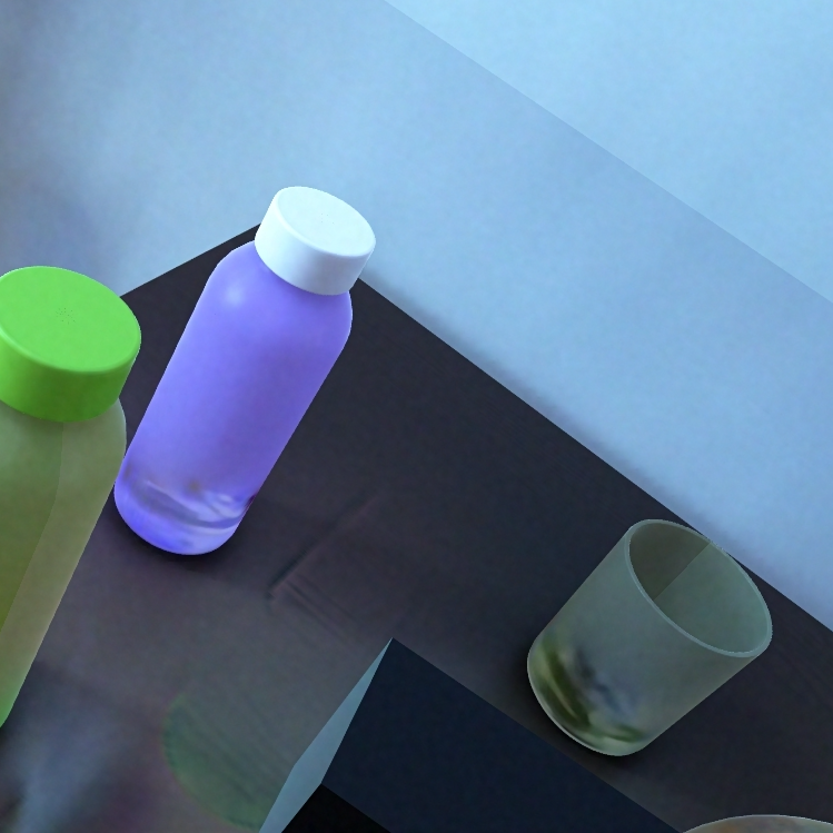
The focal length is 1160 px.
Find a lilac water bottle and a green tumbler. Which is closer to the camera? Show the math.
Lilac water bottle: pixel (276, 334), depth ~ 48.7 cm
Green tumbler: pixel (608, 668), depth ~ 56.3 cm
Compare the depths: 48.7 < 56.3
Closer: lilac water bottle
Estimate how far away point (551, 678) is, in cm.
59.4
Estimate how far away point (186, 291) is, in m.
0.748
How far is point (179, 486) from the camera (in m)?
0.546
